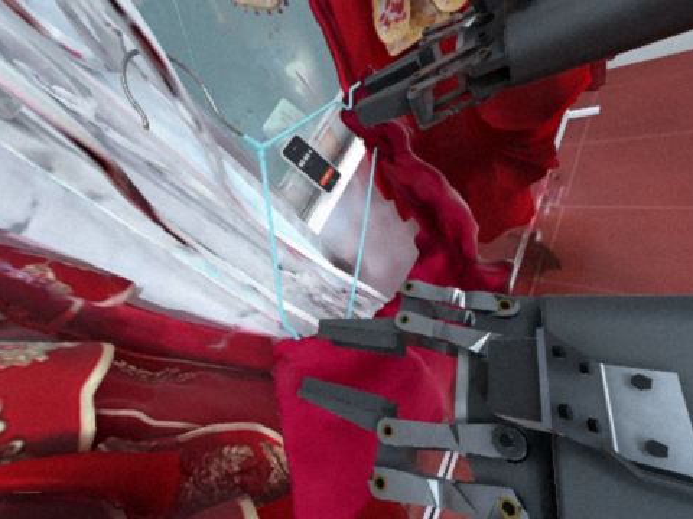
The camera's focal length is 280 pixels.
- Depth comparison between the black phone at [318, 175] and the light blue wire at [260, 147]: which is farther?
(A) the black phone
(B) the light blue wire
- (A)
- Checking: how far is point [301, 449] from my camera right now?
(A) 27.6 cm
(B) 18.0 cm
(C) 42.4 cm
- (B)
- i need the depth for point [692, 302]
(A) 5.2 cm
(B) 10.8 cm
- (B)
